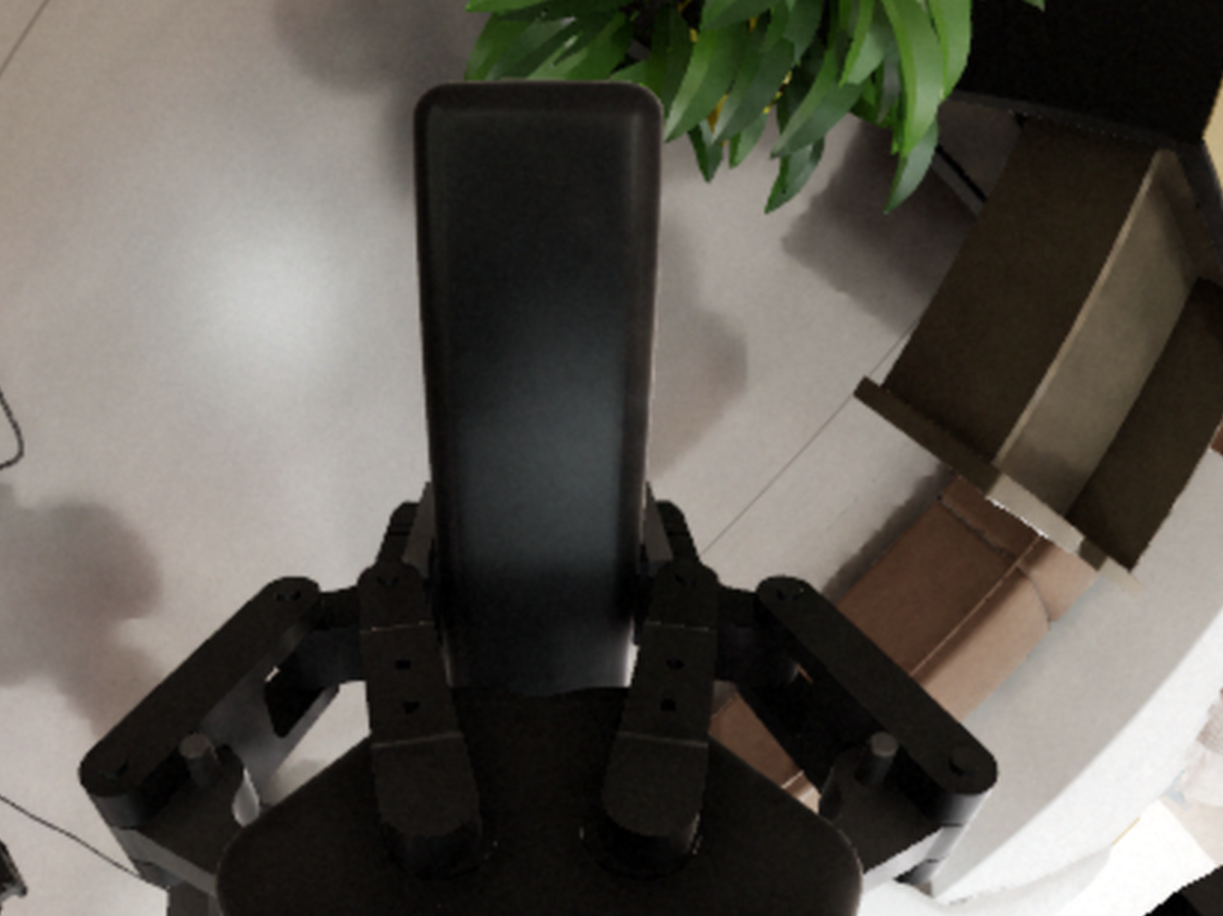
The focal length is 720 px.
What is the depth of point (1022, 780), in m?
0.691
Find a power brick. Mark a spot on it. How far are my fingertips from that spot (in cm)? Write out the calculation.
Where the fingertips would meet: pixel (537, 526), depth ≈ 16.9 cm
Power brick: pixel (510, 191), depth ≈ 10.4 cm
Forward = object depth − fingertip depth = 10.4 − 16.9 = -6.5 cm
Right of the fingertips ≈ -0.4 cm
Down from the fingertips ≈ -6.0 cm
Straight-line distance = √(forward² + right² + down²) = √((-6.5)² + (-0.4)² + (-6.0)²) = 8.9 cm
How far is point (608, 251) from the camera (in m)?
0.108
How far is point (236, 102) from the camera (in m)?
0.472
